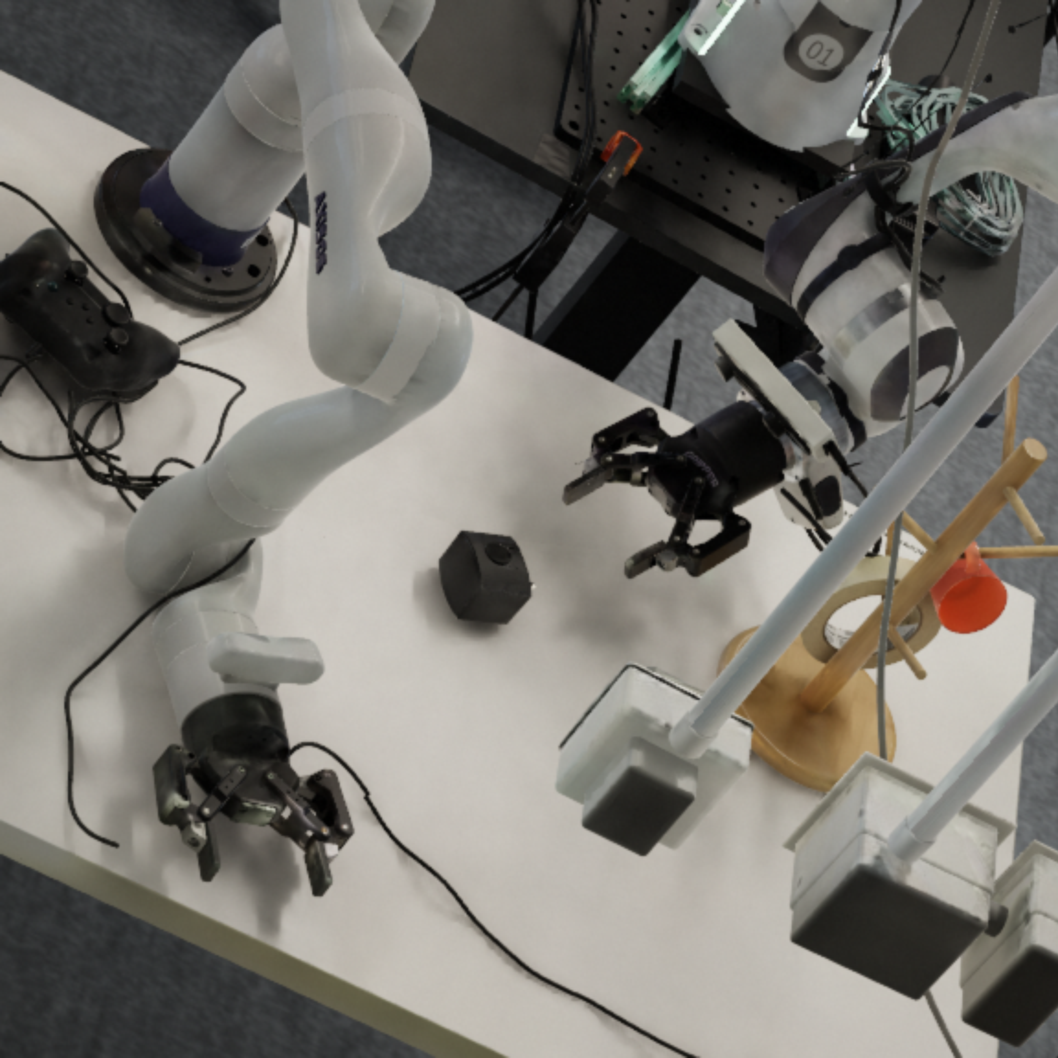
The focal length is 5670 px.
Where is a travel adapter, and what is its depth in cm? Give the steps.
Position in the image: (483, 572)
Endpoints: (439, 572), (532, 582)
Size in the image = sqrt((532 - 439)**2 + (582 - 572)**2) = 94 px
True size ~ 7.6 cm
Distance = focal length * true size / size in the image = 5670 * 7.6 / 94 = 458.4 cm
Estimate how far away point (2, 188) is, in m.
4.487
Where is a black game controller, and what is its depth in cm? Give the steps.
Position in the image: (125, 355)
Endpoints: (5, 258), (141, 388)
Size in the image = sqrt((141 - 5)**2 + (388 - 258)**2) = 188 px
True size ~ 14.4 cm
Distance = focal length * true size / size in the image = 5670 * 14.4 / 188 = 434.3 cm
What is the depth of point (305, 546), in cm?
441.0
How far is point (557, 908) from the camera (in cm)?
430.4
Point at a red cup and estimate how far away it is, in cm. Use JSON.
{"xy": [979, 592], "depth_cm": 452.0}
